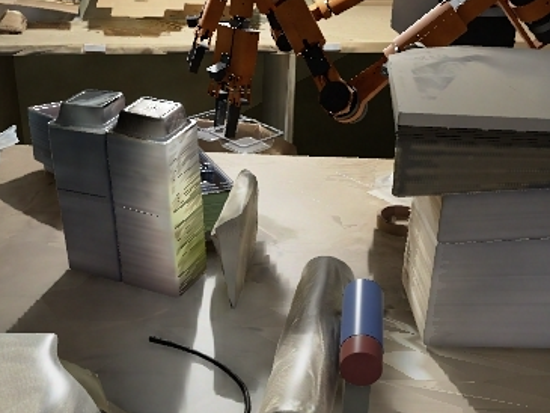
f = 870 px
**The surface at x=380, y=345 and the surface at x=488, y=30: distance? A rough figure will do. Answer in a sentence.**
The segment joining the surface at x=380, y=345 and the surface at x=488, y=30 has a length of 1.0 metres.

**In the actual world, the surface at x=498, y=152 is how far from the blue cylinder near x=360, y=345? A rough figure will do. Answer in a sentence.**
distance from the surface at x=498, y=152 to the blue cylinder near x=360, y=345 is roughly 0.3 metres

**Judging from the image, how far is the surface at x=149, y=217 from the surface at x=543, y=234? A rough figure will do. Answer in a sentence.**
The direct distance between the surface at x=149, y=217 and the surface at x=543, y=234 works out to 0.6 metres.

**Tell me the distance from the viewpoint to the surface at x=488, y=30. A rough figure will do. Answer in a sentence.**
The surface at x=488, y=30 appears at a camera distance of 1.8 metres.

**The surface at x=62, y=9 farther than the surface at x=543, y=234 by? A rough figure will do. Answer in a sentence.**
Behind the surface at x=543, y=234, at a greater camera distance, sits the surface at x=62, y=9, by 1.4 metres.

